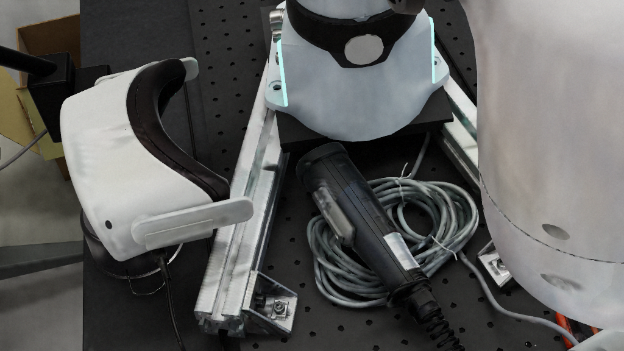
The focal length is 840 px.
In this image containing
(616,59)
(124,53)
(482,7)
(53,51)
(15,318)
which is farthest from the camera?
(53,51)

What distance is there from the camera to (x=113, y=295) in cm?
78.4

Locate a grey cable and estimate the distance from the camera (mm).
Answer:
(448, 245), 753 mm

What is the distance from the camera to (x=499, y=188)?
31.9 cm

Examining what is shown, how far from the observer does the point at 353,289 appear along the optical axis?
28.79 inches

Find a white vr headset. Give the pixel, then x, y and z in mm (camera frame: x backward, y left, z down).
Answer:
[176,198], at (-664, 107, 18)

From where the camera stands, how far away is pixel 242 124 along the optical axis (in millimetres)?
889

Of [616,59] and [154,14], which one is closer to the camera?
[616,59]

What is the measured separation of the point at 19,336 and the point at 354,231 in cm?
104.7

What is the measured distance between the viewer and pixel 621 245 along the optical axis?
0.295m

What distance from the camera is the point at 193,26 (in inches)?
39.03

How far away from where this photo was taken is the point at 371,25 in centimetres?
70.9

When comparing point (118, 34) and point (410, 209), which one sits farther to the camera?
point (118, 34)

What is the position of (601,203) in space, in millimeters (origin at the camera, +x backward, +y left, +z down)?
(-283, -97, 9)

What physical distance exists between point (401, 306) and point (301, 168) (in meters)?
0.160

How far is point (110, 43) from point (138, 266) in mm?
335

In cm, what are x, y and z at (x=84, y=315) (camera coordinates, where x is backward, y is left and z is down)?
(-77.2, 20.9, 12.9)

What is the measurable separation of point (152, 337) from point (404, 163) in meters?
0.296

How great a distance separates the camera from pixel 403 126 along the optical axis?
2.663 ft
